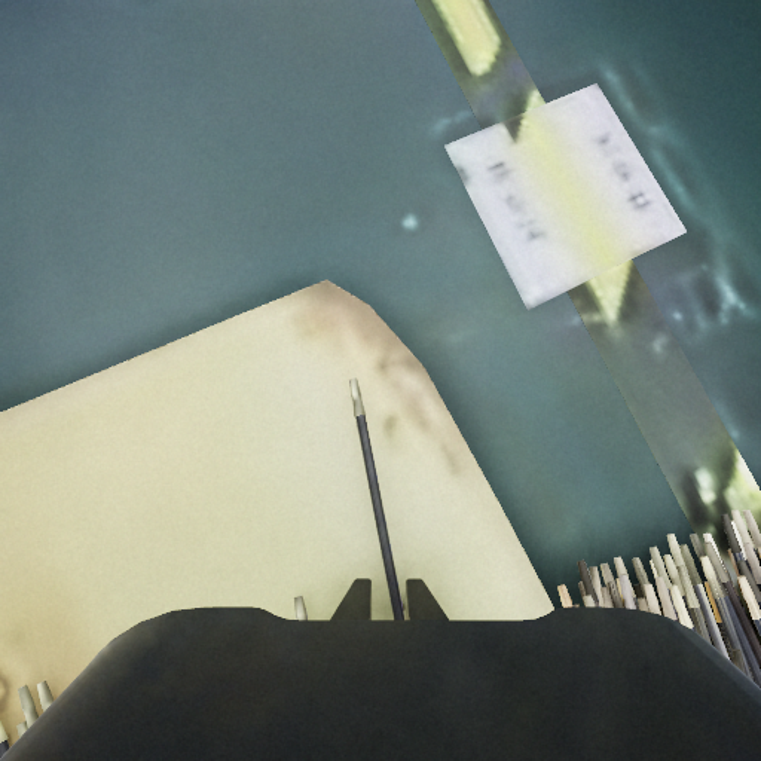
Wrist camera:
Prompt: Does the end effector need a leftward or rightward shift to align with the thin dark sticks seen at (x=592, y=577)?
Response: The answer is right.

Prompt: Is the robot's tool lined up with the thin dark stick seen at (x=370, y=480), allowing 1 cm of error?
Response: No

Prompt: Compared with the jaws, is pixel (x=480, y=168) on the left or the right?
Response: I'm going with right.

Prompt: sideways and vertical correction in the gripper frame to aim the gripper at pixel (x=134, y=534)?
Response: Move 6.5 cm to the left and 1.1 cm up.

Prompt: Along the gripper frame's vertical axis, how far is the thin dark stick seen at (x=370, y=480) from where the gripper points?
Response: The gripper should go 2.1 cm up.

